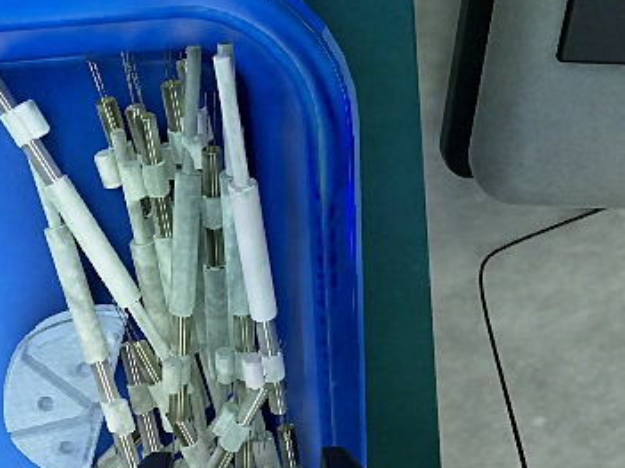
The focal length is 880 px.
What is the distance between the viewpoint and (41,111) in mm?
153

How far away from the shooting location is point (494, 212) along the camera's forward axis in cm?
96.7

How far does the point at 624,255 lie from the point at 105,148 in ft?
3.05

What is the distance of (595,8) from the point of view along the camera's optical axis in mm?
674

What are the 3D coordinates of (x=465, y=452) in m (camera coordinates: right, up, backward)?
(0.191, -0.276, -1.121)

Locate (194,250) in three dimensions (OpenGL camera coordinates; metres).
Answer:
(-0.021, -0.003, -0.152)

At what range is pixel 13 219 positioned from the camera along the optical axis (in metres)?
0.16

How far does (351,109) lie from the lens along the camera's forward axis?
5.13 inches

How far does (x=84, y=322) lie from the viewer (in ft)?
0.52

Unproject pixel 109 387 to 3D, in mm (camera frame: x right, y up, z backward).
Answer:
(-38, -29, -161)

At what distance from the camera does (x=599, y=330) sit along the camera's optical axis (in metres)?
1.05

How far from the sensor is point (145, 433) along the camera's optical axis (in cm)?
17.3

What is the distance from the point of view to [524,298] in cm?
102.0

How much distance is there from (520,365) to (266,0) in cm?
99.4
